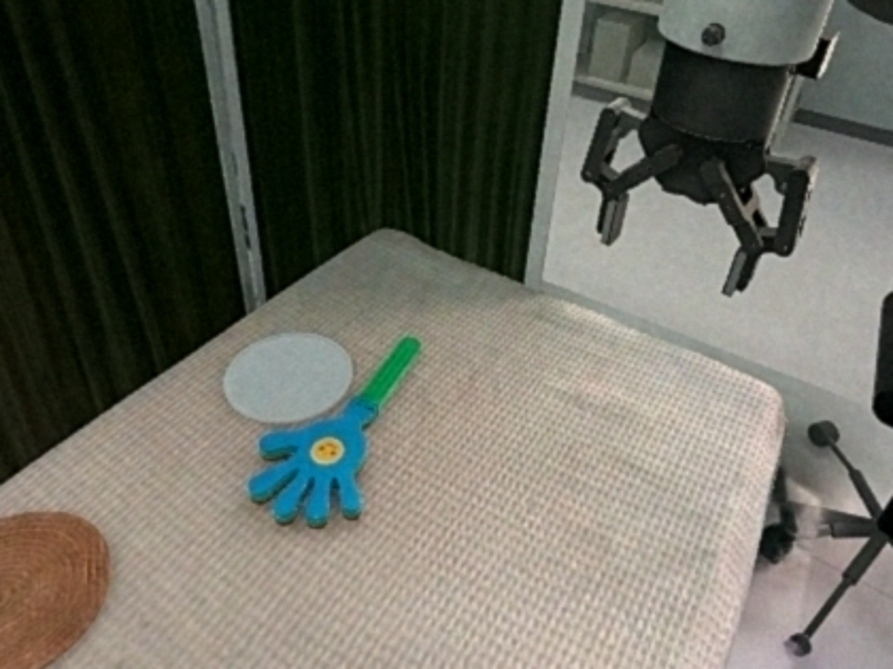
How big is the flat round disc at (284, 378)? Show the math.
True span ~ 14.6 cm
Edges: (225, 378), (352, 378)
Span in pixels = 352 - 225 = 127 px
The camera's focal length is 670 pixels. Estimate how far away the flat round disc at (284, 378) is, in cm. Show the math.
Distance = focal length * true span / span in pixels = 670 * 14.6 / 127 = 77.0 cm
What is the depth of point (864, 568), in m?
1.353
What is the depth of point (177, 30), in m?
0.824
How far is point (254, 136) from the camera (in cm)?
96.3
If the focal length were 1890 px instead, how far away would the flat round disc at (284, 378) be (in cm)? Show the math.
Distance = focal length * true span / span in pixels = 1890 * 14.6 / 127 = 217.3 cm
